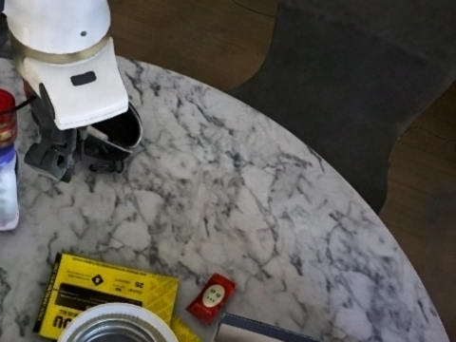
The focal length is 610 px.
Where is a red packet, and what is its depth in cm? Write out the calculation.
Location: (204, 310)
Edge pixels: (201, 291), (222, 304)
Size in the image = √((222 − 201)² + (304 − 291)²) = 25 px
Actual size ≈ 3.1 cm
Depth = focal length × actual size ÷ size in the image = 610 × 3.1 ÷ 25 = 75.6 cm
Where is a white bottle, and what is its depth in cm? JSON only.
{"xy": [1, 212], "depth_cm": 73.2}
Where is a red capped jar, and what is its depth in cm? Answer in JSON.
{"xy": [7, 130], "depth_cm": 66.8}
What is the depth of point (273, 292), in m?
0.775
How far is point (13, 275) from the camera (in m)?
0.740
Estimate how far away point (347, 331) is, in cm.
75.5
